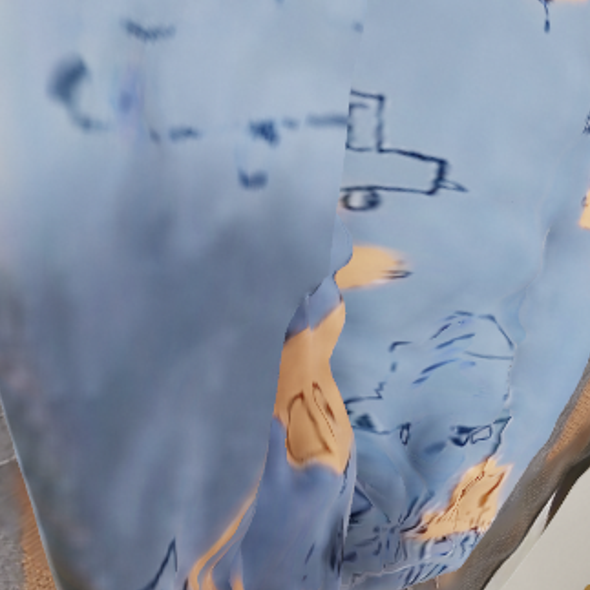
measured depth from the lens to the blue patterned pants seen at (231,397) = 11.2cm
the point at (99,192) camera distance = 7.7cm
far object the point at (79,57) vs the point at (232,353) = the point at (232,353)
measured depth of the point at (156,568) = 9.5cm
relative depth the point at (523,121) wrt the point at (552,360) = -4.5cm
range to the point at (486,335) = 25.1cm
